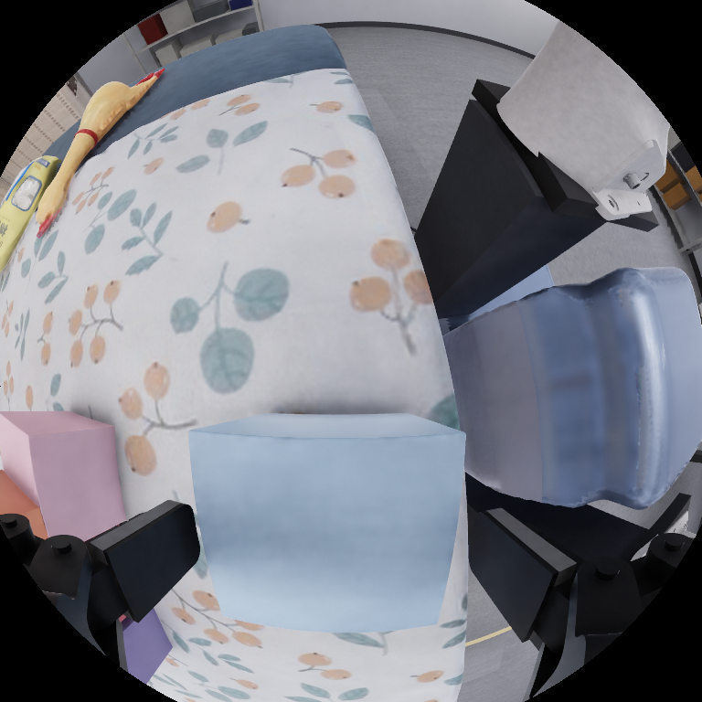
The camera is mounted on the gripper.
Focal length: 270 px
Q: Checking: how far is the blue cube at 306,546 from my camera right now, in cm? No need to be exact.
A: Close to 6 cm.
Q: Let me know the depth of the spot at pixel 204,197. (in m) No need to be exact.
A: It's roughly 0.15 m from the lens.
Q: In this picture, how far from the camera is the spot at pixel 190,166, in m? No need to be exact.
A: Around 0.15 m.
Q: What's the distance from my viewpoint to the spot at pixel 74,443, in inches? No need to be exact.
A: I'd say 3 in.
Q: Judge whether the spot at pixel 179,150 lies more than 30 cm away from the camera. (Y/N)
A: N
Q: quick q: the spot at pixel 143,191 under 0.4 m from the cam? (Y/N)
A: Y
